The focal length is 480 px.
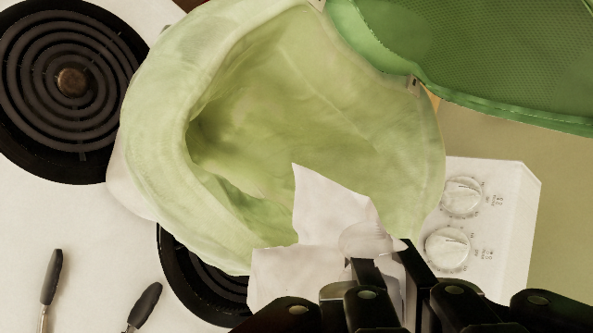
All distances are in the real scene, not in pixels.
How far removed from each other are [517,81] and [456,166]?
0.250 meters

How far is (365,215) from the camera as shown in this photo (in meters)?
0.200

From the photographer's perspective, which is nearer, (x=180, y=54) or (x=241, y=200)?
(x=180, y=54)

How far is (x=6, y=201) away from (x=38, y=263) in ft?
0.211

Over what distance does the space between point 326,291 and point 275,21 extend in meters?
0.275

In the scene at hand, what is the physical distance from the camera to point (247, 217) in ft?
1.242

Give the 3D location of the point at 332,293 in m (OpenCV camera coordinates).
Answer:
(0.010, 0.035, 0.134)

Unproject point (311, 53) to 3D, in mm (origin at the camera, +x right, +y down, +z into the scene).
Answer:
(13, -96, 407)

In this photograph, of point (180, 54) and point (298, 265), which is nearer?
point (298, 265)

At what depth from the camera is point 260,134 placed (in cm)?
55.6

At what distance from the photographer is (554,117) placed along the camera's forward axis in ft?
1.348

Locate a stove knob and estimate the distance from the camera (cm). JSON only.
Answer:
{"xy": [454, 192], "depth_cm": 60.1}

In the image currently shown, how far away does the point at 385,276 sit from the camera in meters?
0.150

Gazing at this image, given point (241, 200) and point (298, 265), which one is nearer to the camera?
point (298, 265)

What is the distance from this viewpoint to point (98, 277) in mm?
486

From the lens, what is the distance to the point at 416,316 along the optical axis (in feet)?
0.440

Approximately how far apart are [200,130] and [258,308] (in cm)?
27.8

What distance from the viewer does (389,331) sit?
9.7 centimetres
